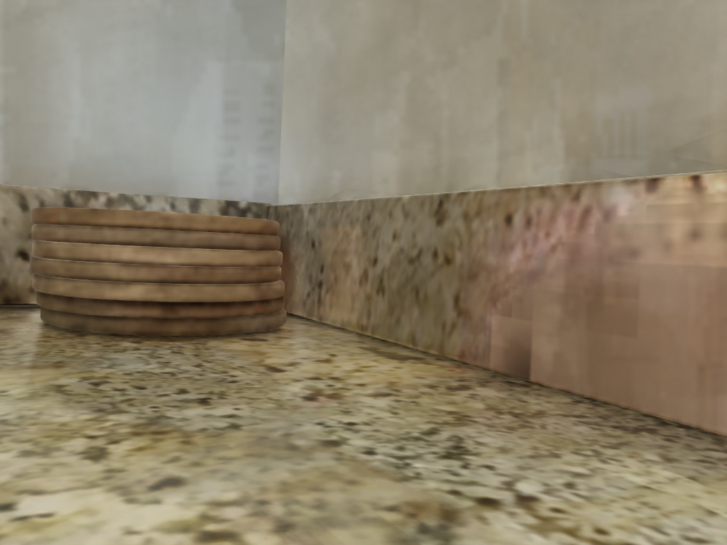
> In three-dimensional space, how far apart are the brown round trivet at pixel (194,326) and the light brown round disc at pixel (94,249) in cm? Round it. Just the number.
8
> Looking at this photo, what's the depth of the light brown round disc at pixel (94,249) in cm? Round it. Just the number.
44
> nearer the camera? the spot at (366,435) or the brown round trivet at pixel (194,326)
spot at (366,435)
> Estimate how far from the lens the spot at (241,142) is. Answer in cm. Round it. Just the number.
68
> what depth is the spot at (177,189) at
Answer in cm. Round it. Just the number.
66
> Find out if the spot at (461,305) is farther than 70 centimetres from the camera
no
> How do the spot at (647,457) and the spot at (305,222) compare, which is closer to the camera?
spot at (647,457)
